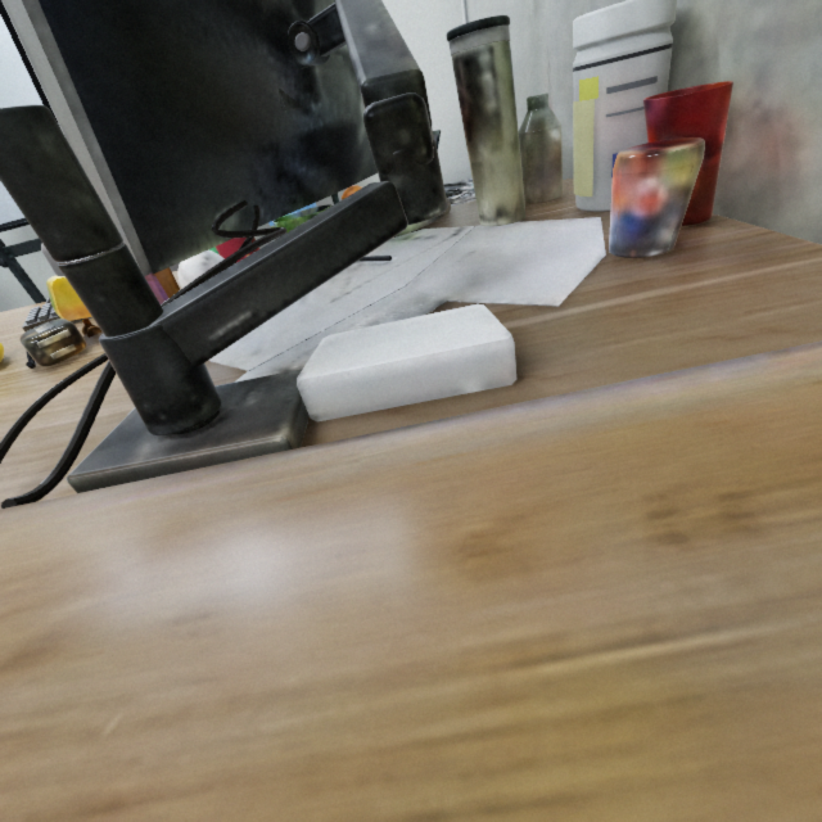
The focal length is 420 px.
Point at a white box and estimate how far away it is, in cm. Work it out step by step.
Position in the image: (407, 351)
Endpoints: (296, 382), (513, 340)
Size in pixels = sqrt((513 - 296)^2 + (382 - 340)^2) = 221 px
Actual size ≈ 14.7 cm
Depth = focal length * actual size / size in pixels = 420 * 14.7 / 221 = 27.9 cm
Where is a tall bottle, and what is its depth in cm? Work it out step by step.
Position in the image: (505, 194)
Endpoints: (462, 123), (517, 119)
Size in pixels = sqrt((517 - 462)^2 + (123 - 119)^2) = 55 px
Actual size ≈ 7.2 cm
Depth = focal length * actual size / size in pixels = 420 * 7.2 / 55 = 55.0 cm
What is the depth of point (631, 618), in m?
0.122
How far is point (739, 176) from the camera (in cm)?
45.9
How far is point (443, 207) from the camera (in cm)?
35.5
